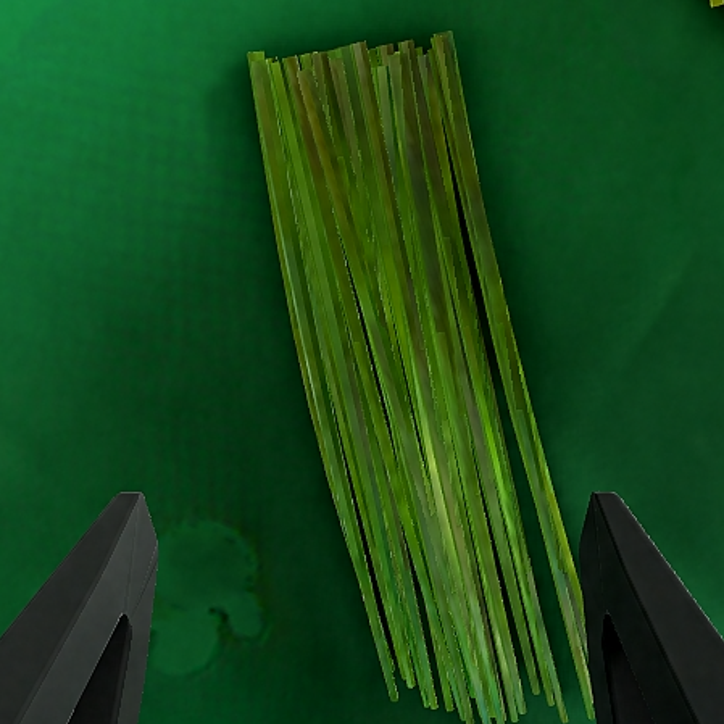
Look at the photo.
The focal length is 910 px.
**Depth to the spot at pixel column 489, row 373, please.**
Estimated at 17.8 centimeters.

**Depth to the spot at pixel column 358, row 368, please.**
Estimated at 17.5 centimeters.

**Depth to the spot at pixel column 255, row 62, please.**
Estimated at 15.5 centimeters.

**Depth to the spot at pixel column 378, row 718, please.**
Estimated at 21.0 centimeters.

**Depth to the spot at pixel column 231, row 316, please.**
Estimated at 17.9 centimeters.

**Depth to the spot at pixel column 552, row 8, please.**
Estimated at 15.8 centimeters.

